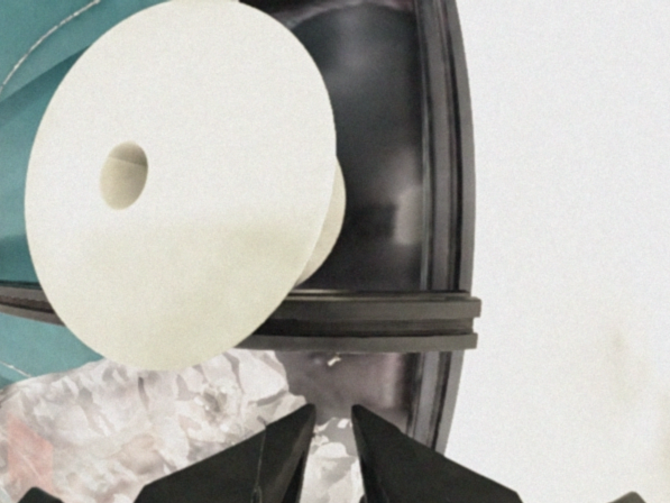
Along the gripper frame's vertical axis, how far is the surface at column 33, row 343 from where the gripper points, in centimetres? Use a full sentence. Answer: The TCP, moving up or down in the end effector's frame to center on the surface at column 33, row 343, needs to go 2 cm down.
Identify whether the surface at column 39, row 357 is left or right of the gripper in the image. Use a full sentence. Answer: Relative to my fingers, the surface at column 39, row 357 is on my left.
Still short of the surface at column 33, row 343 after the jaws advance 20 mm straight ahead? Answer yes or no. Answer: yes
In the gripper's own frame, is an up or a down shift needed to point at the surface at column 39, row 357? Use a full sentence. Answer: For pointing at the surface at column 39, row 357, the required vertical shift in the gripper frame is down.
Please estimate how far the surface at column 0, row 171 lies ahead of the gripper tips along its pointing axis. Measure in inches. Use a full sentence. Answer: The surface at column 0, row 171 lies ahead of the gripper tips, along the gripper axis, by 3 in.
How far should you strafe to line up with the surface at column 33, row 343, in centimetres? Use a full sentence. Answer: Seen from the wrist camera, the surface at column 33, row 343 is offset from the fingertips by 25 cm to the left.
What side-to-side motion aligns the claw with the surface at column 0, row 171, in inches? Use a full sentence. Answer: In the left-right direction, the surface at column 0, row 171 is displaced from the claw by 12 in to the left.
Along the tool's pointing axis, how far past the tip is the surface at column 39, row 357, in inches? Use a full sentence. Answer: The fingertips would come level with the surface at column 39, row 357 after a forward move of 2 in.
